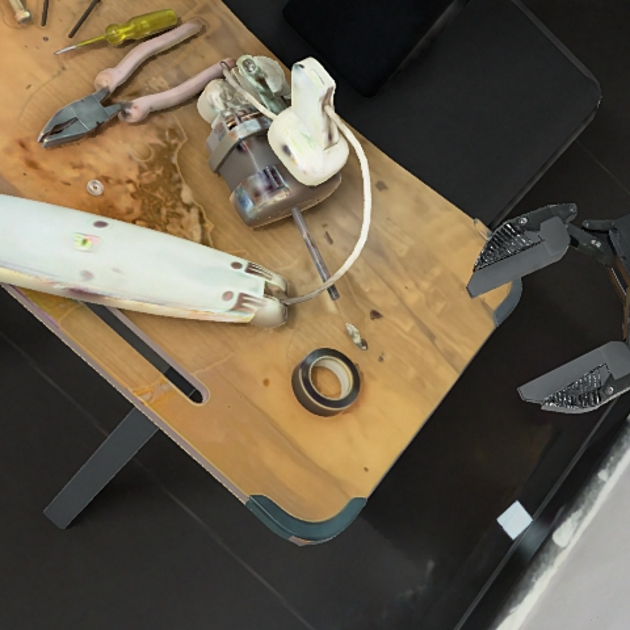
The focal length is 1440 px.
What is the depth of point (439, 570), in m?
1.797
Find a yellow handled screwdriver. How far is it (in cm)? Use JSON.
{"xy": [137, 32], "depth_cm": 126.6}
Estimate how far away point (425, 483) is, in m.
1.841
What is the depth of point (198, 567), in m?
1.649
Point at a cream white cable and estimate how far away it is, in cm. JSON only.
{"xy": [358, 146], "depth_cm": 115.7}
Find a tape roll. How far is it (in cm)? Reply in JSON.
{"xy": [323, 358], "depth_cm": 121.6}
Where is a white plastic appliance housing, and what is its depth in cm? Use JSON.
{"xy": [54, 238], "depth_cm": 111.3}
